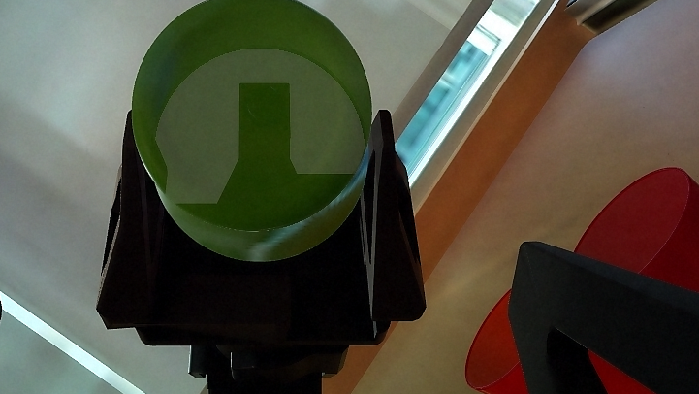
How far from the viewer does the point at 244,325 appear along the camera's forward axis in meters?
0.242

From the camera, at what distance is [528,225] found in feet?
2.323

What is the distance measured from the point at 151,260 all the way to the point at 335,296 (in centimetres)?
8.0

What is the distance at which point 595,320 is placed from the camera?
81 millimetres

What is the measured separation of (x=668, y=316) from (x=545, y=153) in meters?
0.779

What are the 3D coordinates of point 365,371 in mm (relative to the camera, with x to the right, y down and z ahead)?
(21, 245, 920)

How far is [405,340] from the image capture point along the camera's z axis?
2.767 feet

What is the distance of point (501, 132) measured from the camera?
973mm

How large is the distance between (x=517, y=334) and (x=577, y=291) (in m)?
0.022

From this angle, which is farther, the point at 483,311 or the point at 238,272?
the point at 483,311

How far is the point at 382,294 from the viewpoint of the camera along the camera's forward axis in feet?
0.761

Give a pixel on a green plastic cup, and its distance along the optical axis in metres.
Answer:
(259, 107), 0.144 metres

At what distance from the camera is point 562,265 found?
0.291 ft

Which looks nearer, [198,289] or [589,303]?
[589,303]

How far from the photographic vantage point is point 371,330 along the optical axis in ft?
0.867

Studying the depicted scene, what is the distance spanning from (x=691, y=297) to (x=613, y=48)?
848 millimetres

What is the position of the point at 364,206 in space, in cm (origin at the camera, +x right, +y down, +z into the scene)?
(0.5, 0.4, 25.6)

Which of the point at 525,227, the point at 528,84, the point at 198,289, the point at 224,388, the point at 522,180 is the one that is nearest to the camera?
the point at 198,289
